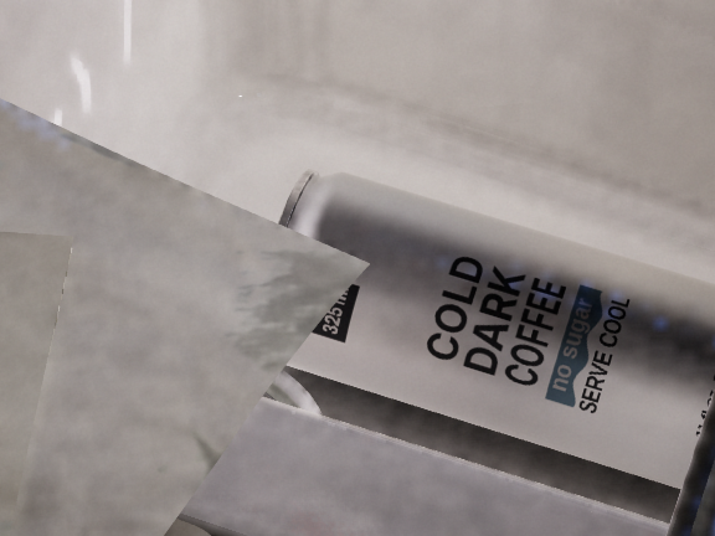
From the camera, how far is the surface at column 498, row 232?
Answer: 63.1 centimetres
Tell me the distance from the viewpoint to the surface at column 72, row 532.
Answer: 34.2 centimetres
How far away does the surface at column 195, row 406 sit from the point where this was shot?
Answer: 36.7 centimetres
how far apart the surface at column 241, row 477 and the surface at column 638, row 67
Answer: 37.1 centimetres
